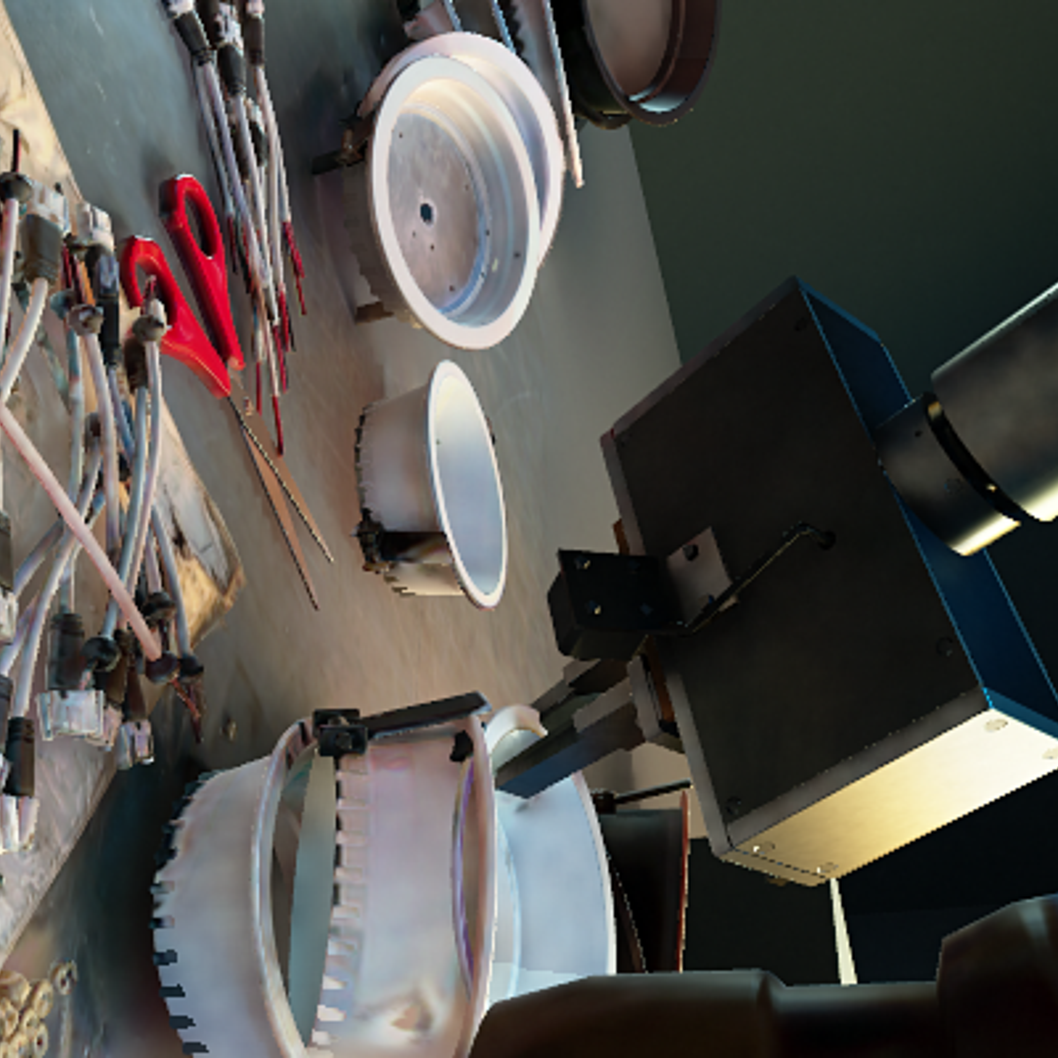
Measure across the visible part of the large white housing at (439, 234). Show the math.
Actual span ≈ 13.7 cm
Edge pixels: (395, 74), (472, 349)
Apparent span = sqrt((472 - 395)^2 + (349 - 74)^2) = 286 px
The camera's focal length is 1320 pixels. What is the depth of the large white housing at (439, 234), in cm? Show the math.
Depth = focal length * actual span / apparent span = 1320 * 13.7 / 286 = 63.2 cm
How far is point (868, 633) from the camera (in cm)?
32.7
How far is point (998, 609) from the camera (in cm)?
33.8
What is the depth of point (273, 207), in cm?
56.9
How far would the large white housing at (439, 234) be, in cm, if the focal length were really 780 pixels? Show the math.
Depth = focal length * actual span / apparent span = 780 * 13.7 / 286 = 37.4 cm
